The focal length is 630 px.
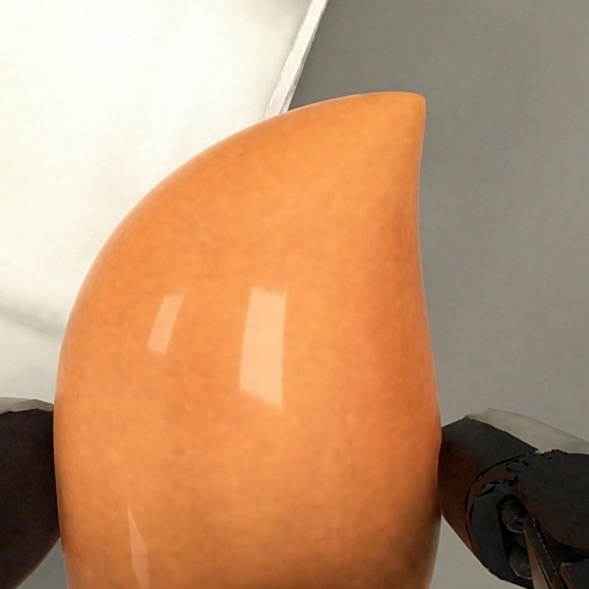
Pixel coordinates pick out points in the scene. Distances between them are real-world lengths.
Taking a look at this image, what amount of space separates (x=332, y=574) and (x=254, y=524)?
0.014 meters

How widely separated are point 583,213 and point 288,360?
0.656ft

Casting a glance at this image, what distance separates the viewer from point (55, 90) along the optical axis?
0.763 feet

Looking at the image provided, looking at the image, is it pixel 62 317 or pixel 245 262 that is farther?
pixel 62 317

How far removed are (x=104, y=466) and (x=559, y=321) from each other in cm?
21.6

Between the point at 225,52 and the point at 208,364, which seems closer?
the point at 208,364

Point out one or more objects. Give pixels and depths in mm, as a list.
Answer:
- orange mango [233, 476]: 83 mm

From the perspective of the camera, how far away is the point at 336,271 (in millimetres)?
86

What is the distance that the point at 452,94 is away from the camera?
232mm

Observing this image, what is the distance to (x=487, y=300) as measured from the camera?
0.254m

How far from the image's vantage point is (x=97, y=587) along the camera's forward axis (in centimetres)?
9.2

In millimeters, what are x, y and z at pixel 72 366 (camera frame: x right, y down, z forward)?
(-32, 10, 92)

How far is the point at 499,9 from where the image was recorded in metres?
0.223

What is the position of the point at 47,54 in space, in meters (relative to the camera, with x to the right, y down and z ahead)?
(-0.089, -0.087, 0.229)

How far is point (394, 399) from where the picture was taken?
0.091 m

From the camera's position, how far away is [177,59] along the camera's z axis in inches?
8.99

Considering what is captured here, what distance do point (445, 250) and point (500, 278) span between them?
26 mm

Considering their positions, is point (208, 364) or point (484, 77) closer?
point (208, 364)
